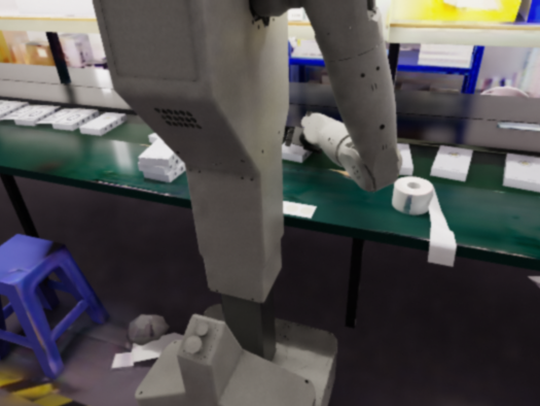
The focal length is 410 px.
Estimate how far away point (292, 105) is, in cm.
201.7
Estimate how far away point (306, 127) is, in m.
1.291
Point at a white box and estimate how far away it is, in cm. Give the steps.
Position in the image: (460, 158)
Edge pixels: (435, 159), (468, 165)
Span in pixels = sqrt((468 - 435)^2 + (165 - 159)^2) = 34 px
Actual span ≈ 10.7 cm
Distance from the camera = focal length * actual span / span in pixels = 410 * 10.7 / 34 = 129.0 cm
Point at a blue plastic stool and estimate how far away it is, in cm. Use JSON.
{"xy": [34, 259], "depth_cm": 155.2}
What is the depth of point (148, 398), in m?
1.104
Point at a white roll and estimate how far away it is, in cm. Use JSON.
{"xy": [404, 199], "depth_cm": 117.7}
